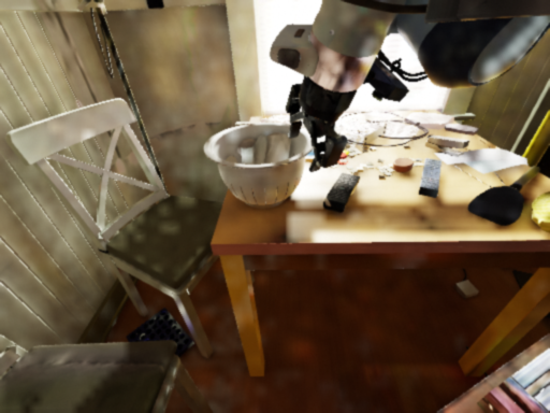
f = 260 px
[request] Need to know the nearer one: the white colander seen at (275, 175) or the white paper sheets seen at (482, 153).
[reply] white colander
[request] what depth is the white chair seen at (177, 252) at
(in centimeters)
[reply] 88.8
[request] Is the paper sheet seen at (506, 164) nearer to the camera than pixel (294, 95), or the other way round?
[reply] pixel (294, 95)
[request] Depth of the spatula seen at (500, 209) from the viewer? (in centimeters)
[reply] 59.3
